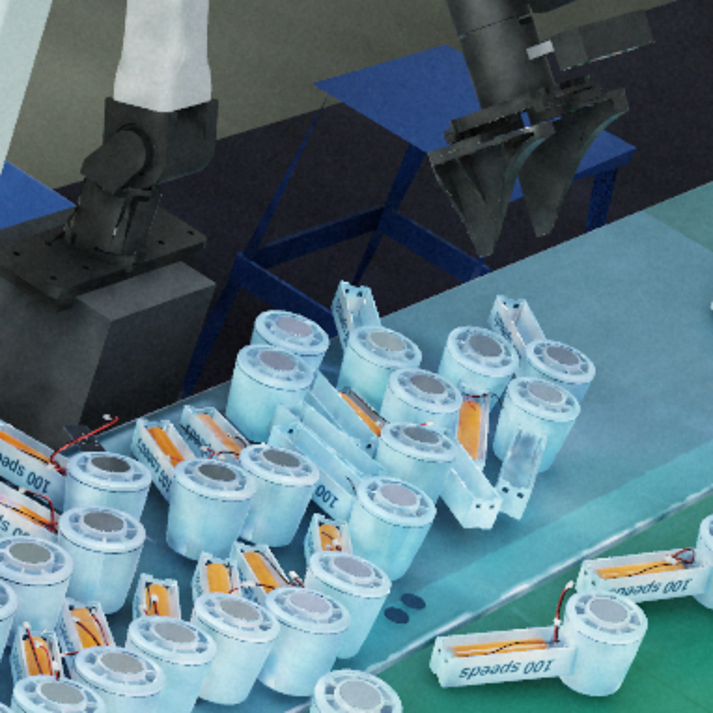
Query: What is the distance between the camera and the blue fan housing at [69, 488] (feet)? Round it. Leave out the unit.
Result: 8
Query: Report the depth value at pixel [200, 148]. Answer in feet. Round it. Leave out the unit.
Result: 9
Query: Estimate depth: pixel [256, 452]. Answer in feet. Round it. Leave out the unit.
Result: 9
Query: Give me the depth of pixel [56, 411]. Answer in feet. Round it. Leave out the unit.
Result: 10
Query: How far away from the viewer does pixel [86, 243] sit (feet)? Round it. Leave out the unit.
Result: 9
Query: If I'm looking through this camera, how far away is pixel [615, 357] (feet)? Round it. Leave out the unit.
Result: 10
Query: What's the depth of pixel [84, 372] in this frame (feet)? Round it. Leave out the unit.
Result: 9
Query: how far away is pixel [508, 573] from the camera in this shot
Answer in feet. Round it. Leave out the unit.
Result: 9
